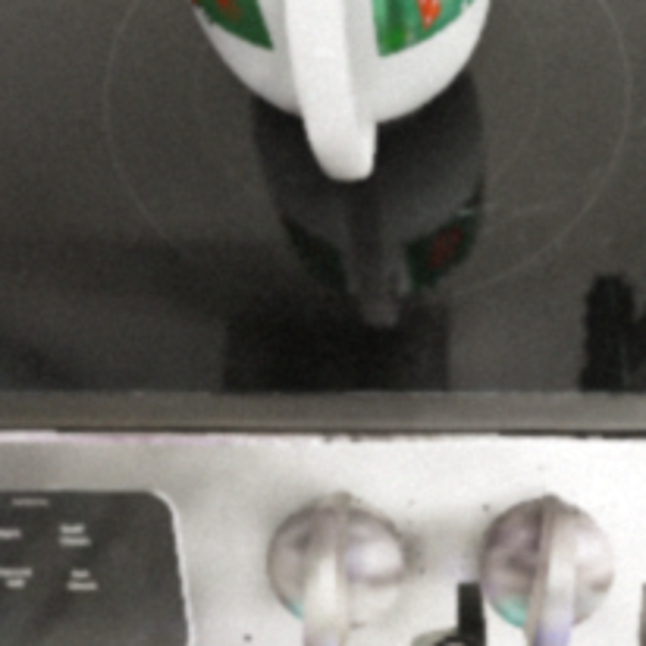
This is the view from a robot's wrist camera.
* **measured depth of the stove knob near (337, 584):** 16.3 centimeters.
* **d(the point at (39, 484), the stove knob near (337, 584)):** 12.6 centimeters.
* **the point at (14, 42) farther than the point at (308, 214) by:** 8.0 centimeters.
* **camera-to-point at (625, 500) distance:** 17.2 centimeters.
